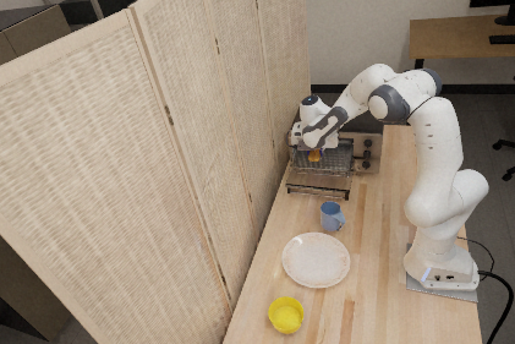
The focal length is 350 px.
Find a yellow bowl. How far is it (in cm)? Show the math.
Position in the image: (292, 315)
Opposite edges: (273, 301), (299, 327)
Apparent size = √((299 - 273)² + (327 - 301)²) = 37 px
True size ≈ 12.2 cm
Distance = focal length × true size / apparent size = 350 × 12.2 / 37 = 115.4 cm
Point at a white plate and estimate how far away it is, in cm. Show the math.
Position in the image: (303, 260)
Opposite edges: (281, 260), (349, 260)
Apparent size = 349 - 281 = 68 px
True size ≈ 25.4 cm
Distance = focal length × true size / apparent size = 350 × 25.4 / 68 = 130.7 cm
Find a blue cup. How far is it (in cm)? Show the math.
Position in the image: (329, 211)
Opposite edges: (333, 202), (333, 231)
Apparent size = 231 - 202 = 29 px
True size ≈ 11.8 cm
Distance = focal length × true size / apparent size = 350 × 11.8 / 29 = 142.4 cm
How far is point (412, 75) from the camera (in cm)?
98.2
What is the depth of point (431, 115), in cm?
91.9
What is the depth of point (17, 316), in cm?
197.3
